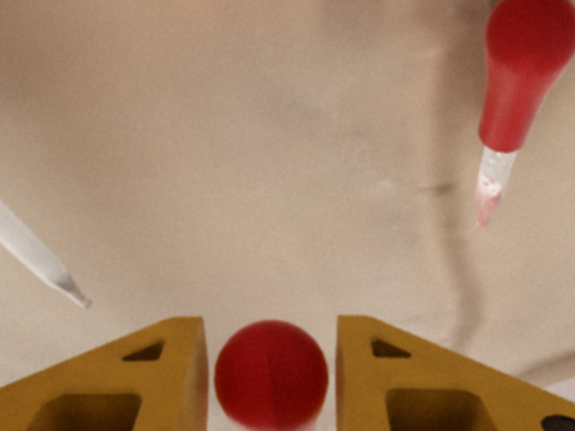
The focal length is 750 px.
Depth estimate for pixel (379, 149), please.
1: 16.6 cm
2: 71.5 cm
3: 34.5 cm
4: 148.2 cm
Answer: 1
Judging by depth only, is pixel (564, 96) nearer to the viewer than pixel (22, 19)?
1: Yes
2: No
Answer: 2
Please report the distance between the lens and pixel (107, 190).
1: 17.0 cm
2: 9.6 cm
Answer: 1
Estimate the camera's range to pixel (100, 223).
1: 18.2 cm
2: 9.3 cm
Answer: 1
